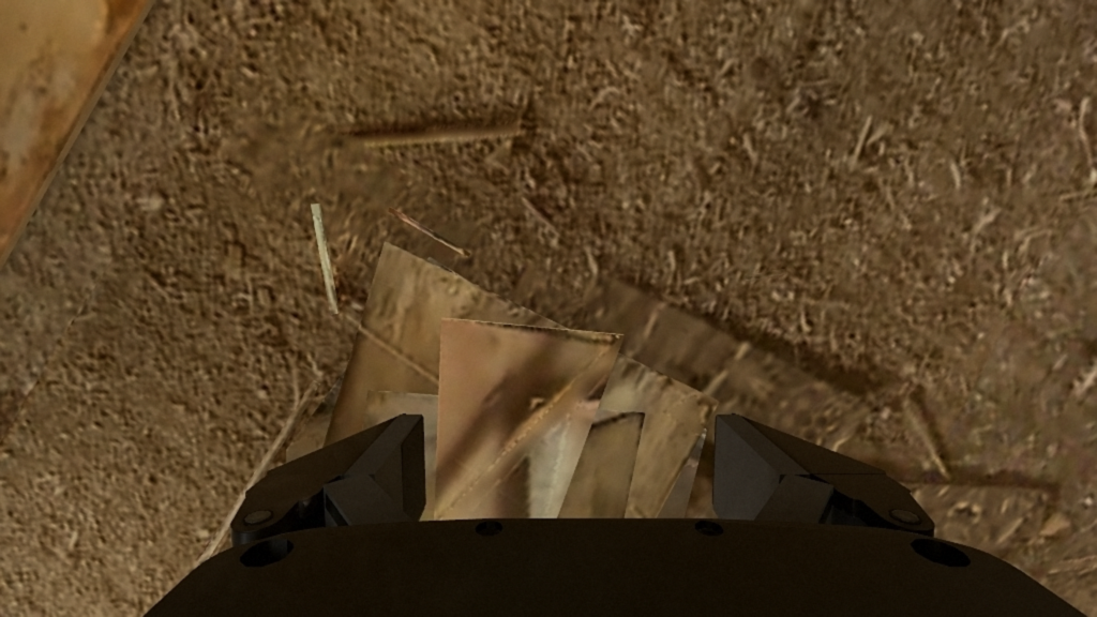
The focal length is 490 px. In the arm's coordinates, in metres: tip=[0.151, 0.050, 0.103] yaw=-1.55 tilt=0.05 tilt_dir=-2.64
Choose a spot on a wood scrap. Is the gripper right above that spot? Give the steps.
Wood scrap: at (534, 412)
Spot straight below the gripper: (560, 398)
Error right in the image: about -0.010 m
Error up in the image: about -0.006 m
Image right, in the arm's axes = (cos(yaw), sin(yaw)) = (cos(-1.55), sin(-1.55)) = (0.021, -1.000)
Image up, in the arm's axes = (-sin(yaw), cos(yaw)) = (1.000, 0.021)
Move = error right * image right + error up * image up = -0.010 * (0.021, -1.000) + (-0.006) * (1.000, 0.021) = (-0.006, 0.010) m
Target = tip + move = (0.151, 0.050) + (-0.006, 0.010) = (0.145, 0.060) m
Length of the move = sqrt((-0.006)^2 + 0.010^2) = 0.012 m
Lined up (within 0.02 m)? 0.012 < 0.02, so yes
